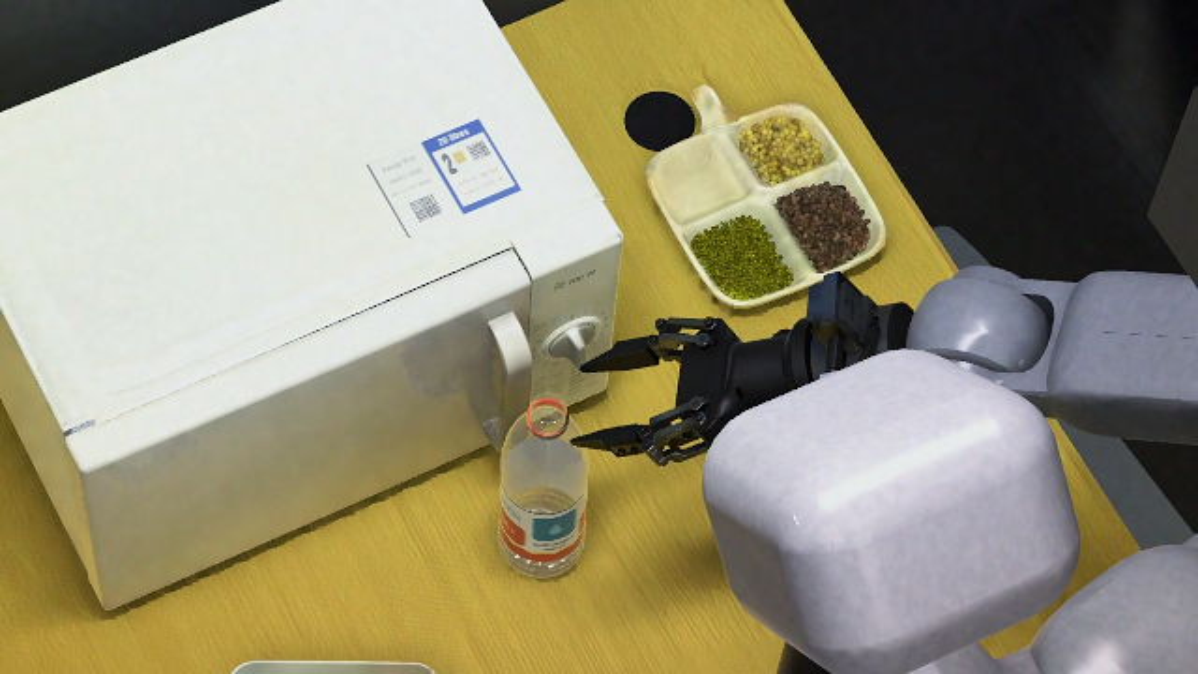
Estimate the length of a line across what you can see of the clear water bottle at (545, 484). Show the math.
True span ≈ 6.5 cm
Opposite edges: (499, 483), (587, 486)
Apparent span = sqrt((587 - 499)^2 + (486 - 483)^2) = 88 px
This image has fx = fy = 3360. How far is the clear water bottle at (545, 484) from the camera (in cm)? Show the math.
Depth = focal length * true span / apparent span = 3360 * 6.5 / 88 = 248.2 cm
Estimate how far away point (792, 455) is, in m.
1.579
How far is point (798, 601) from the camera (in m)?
1.571
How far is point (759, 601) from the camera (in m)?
1.623
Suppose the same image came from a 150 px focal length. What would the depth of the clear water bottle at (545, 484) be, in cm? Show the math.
Depth = focal length * true span / apparent span = 150 * 6.5 / 88 = 11.1 cm
